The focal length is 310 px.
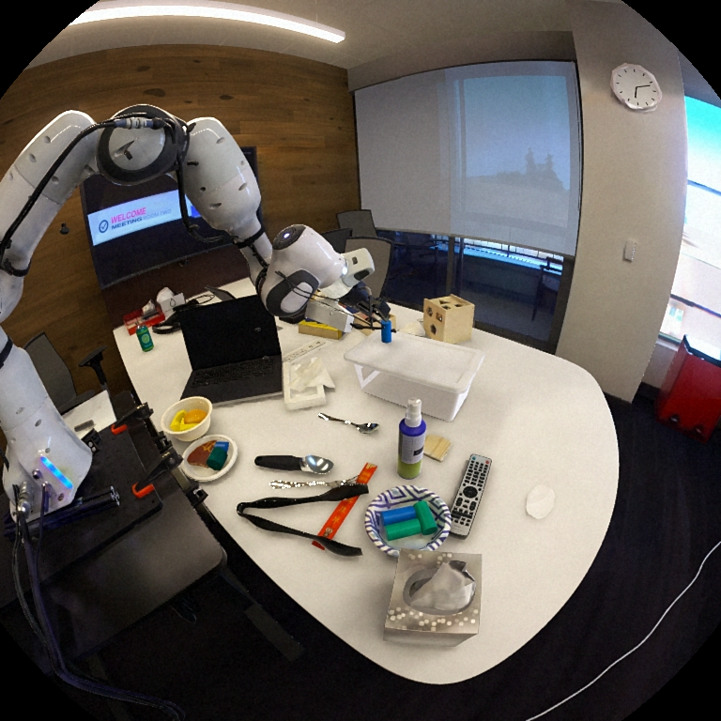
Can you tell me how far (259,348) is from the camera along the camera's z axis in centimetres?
103.1

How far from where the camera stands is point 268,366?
3.219ft

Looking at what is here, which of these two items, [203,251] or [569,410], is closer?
[569,410]

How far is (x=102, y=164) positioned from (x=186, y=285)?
189.3 centimetres

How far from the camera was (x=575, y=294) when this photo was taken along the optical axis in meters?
1.640

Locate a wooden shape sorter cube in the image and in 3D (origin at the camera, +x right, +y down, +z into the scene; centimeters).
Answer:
[453,320], at (32.8, -14.0, 103.8)

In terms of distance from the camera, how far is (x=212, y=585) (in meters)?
0.662

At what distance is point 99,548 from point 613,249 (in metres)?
2.411

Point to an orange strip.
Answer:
[332,527]

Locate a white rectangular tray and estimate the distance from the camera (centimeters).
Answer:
(313, 392), 86.1 centimeters

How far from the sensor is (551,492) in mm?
513

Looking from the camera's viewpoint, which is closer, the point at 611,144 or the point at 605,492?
the point at 605,492

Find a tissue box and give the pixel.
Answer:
(438, 607)

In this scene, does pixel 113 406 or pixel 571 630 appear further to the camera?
pixel 571 630

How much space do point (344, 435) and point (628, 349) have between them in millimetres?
1984

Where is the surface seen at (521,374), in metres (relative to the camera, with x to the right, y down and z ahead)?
(0.518, 0.044, 0.894)

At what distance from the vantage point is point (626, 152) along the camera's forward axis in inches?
39.05

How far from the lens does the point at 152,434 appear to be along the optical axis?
1.857 ft

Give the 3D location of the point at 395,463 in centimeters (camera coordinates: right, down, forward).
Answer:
(7.6, 22.3, 63.8)

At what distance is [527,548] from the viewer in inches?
16.58

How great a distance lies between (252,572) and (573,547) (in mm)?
1197
